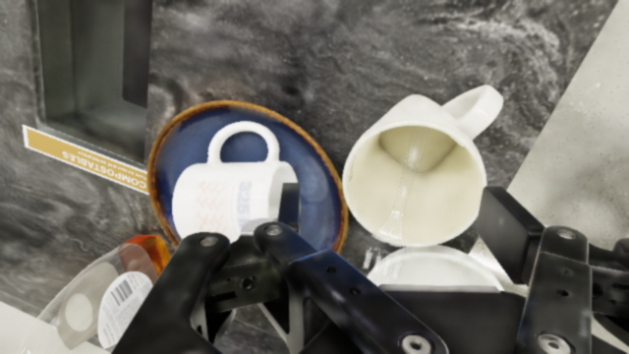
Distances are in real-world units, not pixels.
- how far between the spot at (x=179, y=272) and the spot at (x=383, y=70)
- Looks like 28.7 centimeters.
- how far between the spot at (x=172, y=129) and the spot at (x=276, y=144)
- Looks like 11.5 centimeters.
- how far between the spot at (x=327, y=6) and the spot at (x=490, y=116)
- Looks like 17.1 centimeters.
- What depth does the camera see the spot at (x=383, y=70) at?
- Roughly 34.5 centimeters from the viewpoint.
- Is the spot at (x=327, y=6) or is the spot at (x=172, y=129) the farther one from the camera?
- The spot at (x=172, y=129), by depth.
- What's the camera depth reading for the spot at (x=566, y=106)?
- Roughly 44.4 centimeters.
- what depth is the spot at (x=179, y=272) at
- Looks like 9.9 centimeters.
